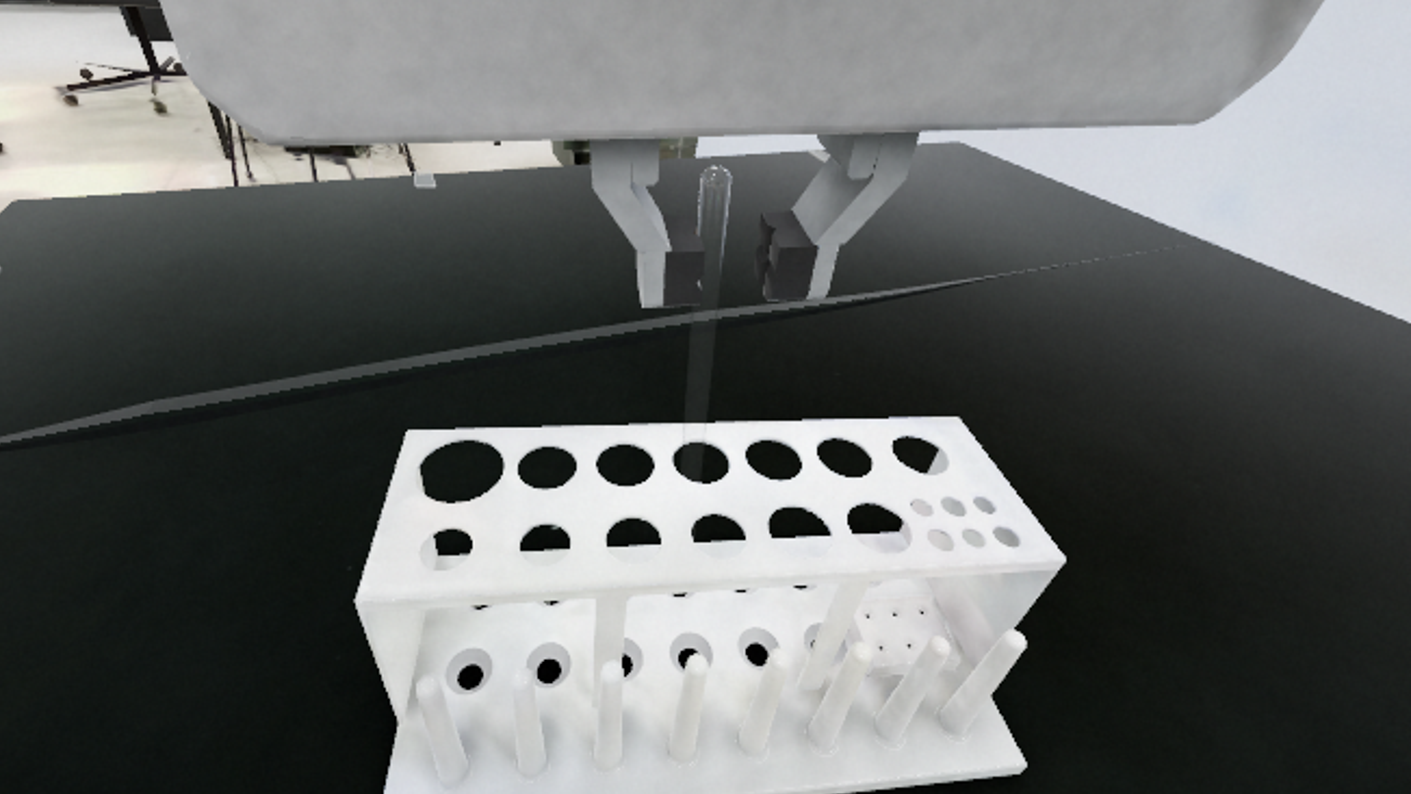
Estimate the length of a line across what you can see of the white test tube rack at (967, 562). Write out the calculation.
Real size ≈ 23.9 cm
Edges: (368, 639), (1048, 581)
Size in pixels = √((1048 - 368)² + (639 - 581)²) = 682 px
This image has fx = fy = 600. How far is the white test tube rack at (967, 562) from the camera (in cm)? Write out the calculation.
Depth = focal length × real size / size in pixels = 600 × 23.9 / 682 = 21.0 cm
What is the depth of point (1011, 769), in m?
0.22
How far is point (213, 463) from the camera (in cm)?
31.9
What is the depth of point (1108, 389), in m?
0.43
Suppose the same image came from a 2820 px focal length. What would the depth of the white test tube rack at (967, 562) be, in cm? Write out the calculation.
Depth = focal length × real size / size in pixels = 2820 × 23.9 / 682 = 98.8 cm
